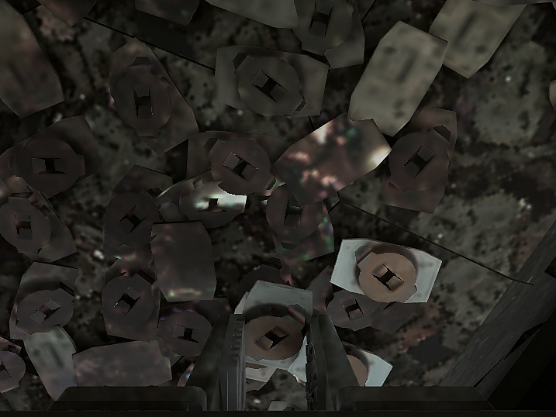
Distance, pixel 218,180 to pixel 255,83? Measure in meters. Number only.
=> 0.030
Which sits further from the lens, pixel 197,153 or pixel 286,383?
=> pixel 286,383
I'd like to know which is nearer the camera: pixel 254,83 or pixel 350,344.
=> pixel 254,83
